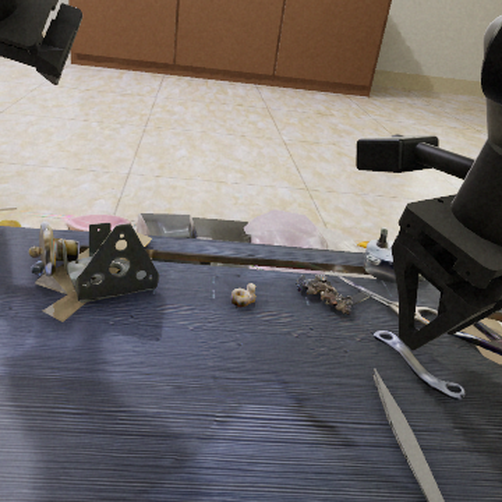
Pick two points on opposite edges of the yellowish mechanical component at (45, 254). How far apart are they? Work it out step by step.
Physical span ≈ 4.7 cm
Edges: (44, 221), (47, 275)
Apparent span = √((47 − 44)² + (275 − 221)²) = 54 px
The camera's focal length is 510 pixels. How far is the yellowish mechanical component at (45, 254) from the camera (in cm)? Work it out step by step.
Depth = focal length × physical span / apparent span = 510 × 4.7 / 54 = 44.4 cm
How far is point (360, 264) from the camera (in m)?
0.503
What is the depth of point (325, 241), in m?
0.983
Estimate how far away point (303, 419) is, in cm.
31.5
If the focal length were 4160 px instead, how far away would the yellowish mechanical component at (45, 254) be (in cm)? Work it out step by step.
Depth = focal length × physical span / apparent span = 4160 × 4.7 / 54 = 362.1 cm
